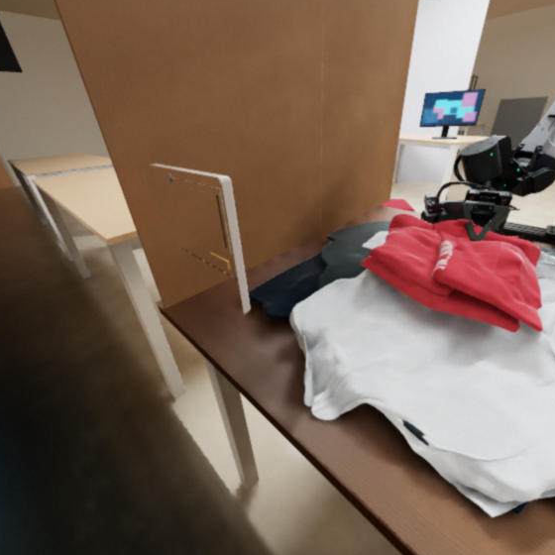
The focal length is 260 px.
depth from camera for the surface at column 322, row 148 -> ~60.2 cm
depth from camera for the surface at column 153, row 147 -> ~37.6 cm
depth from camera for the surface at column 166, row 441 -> ~102.5 cm
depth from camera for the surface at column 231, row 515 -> ~82.7 cm
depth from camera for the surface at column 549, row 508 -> ~21.8 cm
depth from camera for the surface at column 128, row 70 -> ~32.6 cm
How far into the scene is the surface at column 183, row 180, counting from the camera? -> ~42.2 cm
